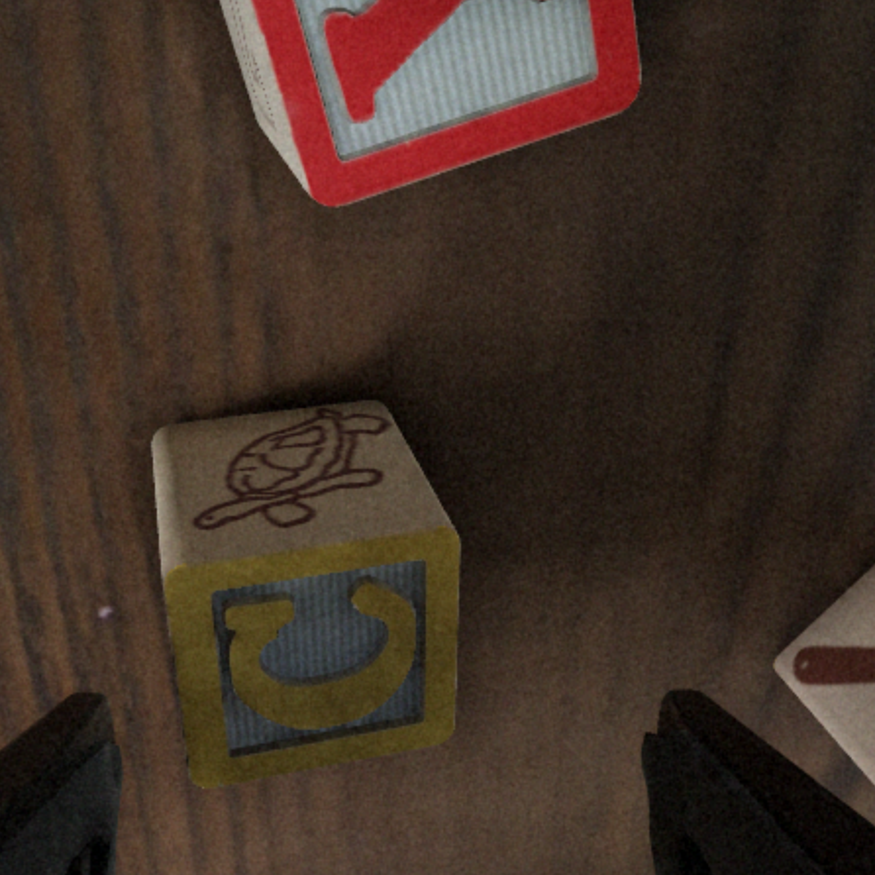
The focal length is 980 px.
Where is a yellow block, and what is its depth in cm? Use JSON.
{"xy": [340, 532], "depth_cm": 9.7}
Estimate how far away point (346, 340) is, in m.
0.120
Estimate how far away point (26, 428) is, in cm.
11.6
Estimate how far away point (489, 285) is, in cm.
12.1
